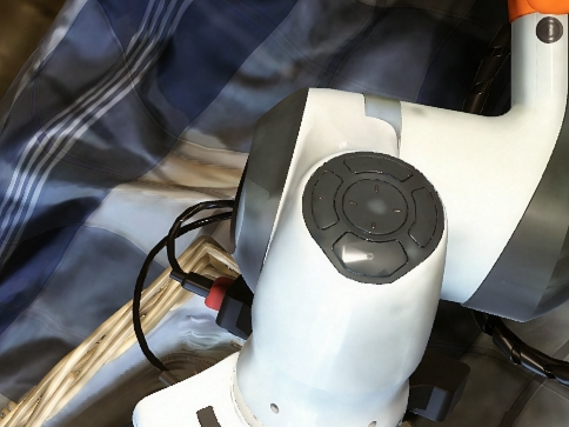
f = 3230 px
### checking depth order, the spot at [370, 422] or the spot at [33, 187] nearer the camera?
Checking the spot at [370, 422] against the spot at [33, 187], the one with less depth is the spot at [370, 422].

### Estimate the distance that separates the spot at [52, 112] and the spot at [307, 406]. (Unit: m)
Between the spot at [52, 112] and the spot at [307, 406], the distance is 0.90 m.

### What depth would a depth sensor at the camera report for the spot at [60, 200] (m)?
From the viewpoint of this photo, the spot at [60, 200] is 2.40 m away.

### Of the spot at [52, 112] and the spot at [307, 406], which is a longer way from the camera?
Of the spot at [52, 112] and the spot at [307, 406], the one with the larger depth is the spot at [52, 112].

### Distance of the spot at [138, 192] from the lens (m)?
Looking through the camera, the spot at [138, 192] is about 2.37 m away.

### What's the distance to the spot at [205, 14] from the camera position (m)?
From the lens, the spot at [205, 14] is about 2.37 m away.

